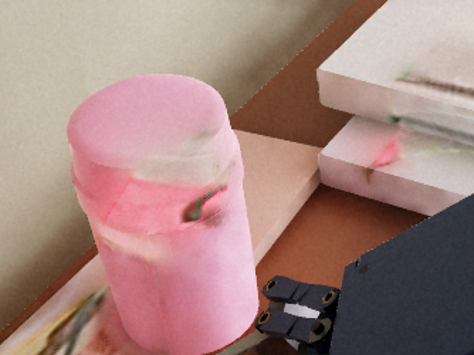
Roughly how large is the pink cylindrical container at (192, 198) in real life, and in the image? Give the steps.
Actual size ≈ 14.2 cm
Edge pixels: (127, 78), (217, 349)
Size in pixels = √((217 - 127)² + (349 - 78)²) = 286 px
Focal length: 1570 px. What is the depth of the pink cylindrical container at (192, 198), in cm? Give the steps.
Distance from the camera = focal length · actual size / size in pixels = 1570 · 14.2 / 286 = 78.0 cm
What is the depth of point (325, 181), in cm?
90.1
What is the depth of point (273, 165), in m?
0.905
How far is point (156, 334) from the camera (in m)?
0.782
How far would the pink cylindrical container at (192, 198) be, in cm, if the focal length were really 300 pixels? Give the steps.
Distance from the camera = focal length · actual size / size in pixels = 300 · 14.2 / 286 = 14.9 cm
